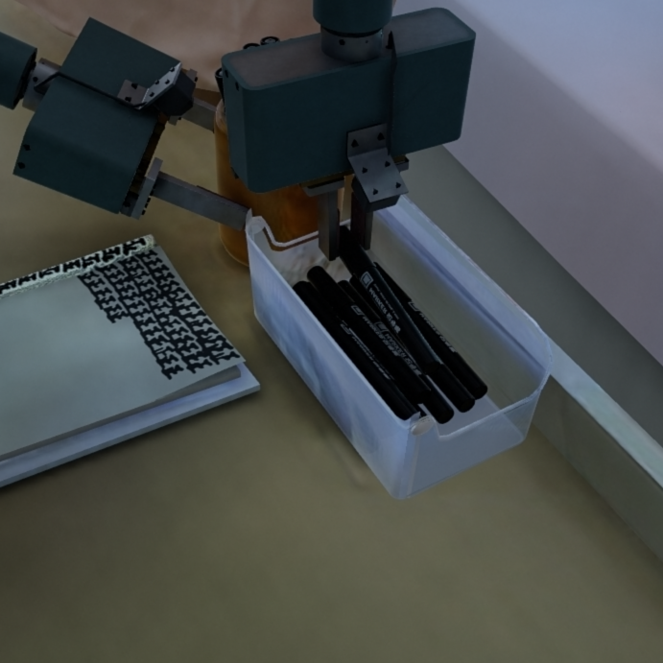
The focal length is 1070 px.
**Could you estimate how far the white notebook at (92, 375) is from the camera in millimetres? Number only.**
692

**Distance, the black marker at (426, 359) to the spot at pixel (368, 267) in millimetres? Number only.**
88

**depth from camera for the white plastic box at (515, 380)
I need it in millimetres. Number only.**
665

**How far is the black cylinder at (352, 252) from me, looking through this camera in millimetres? Number only.**
725

**How long would a straight line from the black cylinder at (352, 252) to the white notebook at (92, 375) be in millimetres? Number only.**
190

**Estimate how far from the lens the black marker at (426, 359) is. I need it in millimetres. Number only.**
659

**Along the viewing direction, how far away is the spot at pixel (368, 267) in millimetres? Number only.**
715

